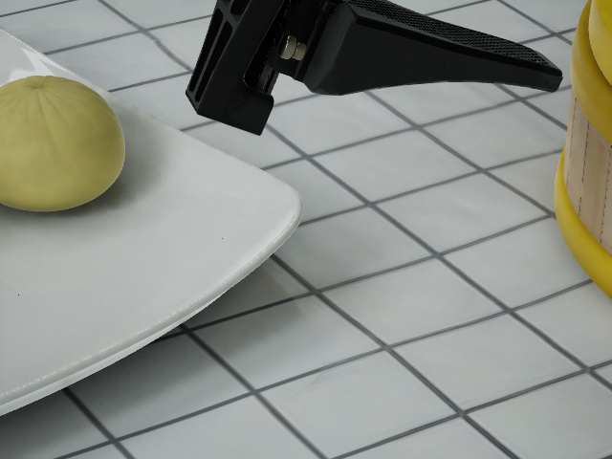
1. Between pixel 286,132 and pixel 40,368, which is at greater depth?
pixel 286,132
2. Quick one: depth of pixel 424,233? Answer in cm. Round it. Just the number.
78
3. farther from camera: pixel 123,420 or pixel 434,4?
pixel 434,4
